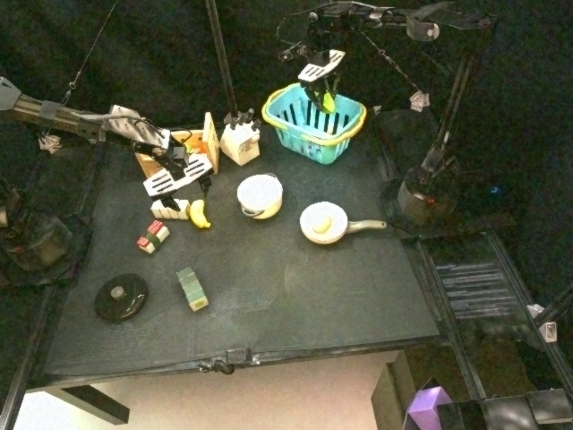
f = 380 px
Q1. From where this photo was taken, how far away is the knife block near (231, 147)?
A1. 42.0 inches

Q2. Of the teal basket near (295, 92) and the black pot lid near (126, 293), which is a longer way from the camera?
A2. The teal basket

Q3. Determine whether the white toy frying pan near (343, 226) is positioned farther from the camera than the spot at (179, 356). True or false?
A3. True

